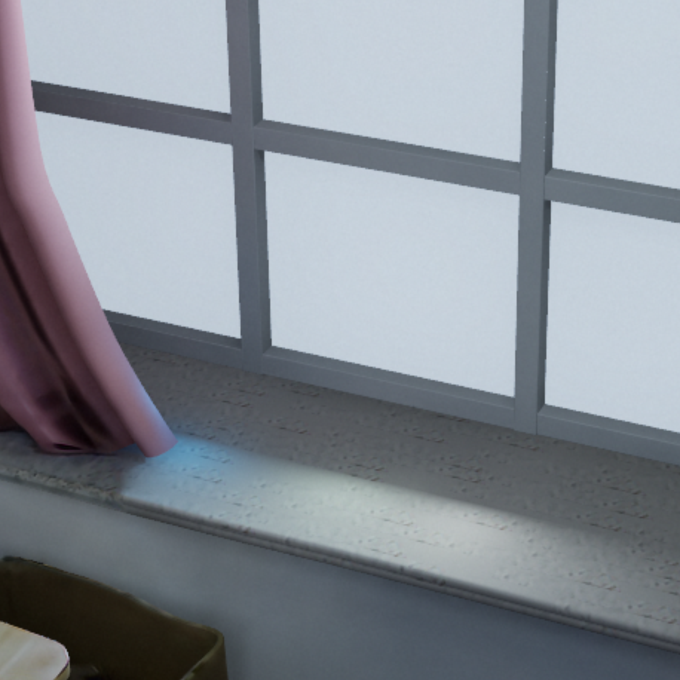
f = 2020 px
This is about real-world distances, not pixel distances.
* **pixel 229,21 distance from pixel 624,210:** 0.86 metres
* **pixel 187,625 depth (from camera):** 3.99 metres
* **pixel 624,210 range from camera:** 3.78 metres
* **sensor-to-pixel 521,263 distance:** 3.92 metres
* **estimated depth of pixel 229,21:** 3.95 metres
* **pixel 538,365 distance from viewpoint:** 4.02 metres
* **distance pixel 538,365 to pixel 187,625:** 0.86 metres
* **pixel 23,429 z distance from camera:** 4.15 metres
